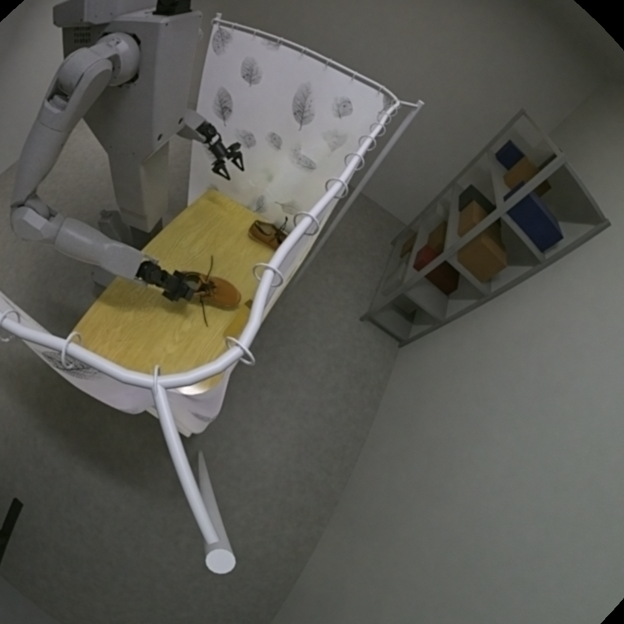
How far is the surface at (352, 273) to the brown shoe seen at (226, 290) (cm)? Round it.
156
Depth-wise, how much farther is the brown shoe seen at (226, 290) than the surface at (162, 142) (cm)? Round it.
32
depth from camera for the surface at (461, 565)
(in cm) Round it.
66
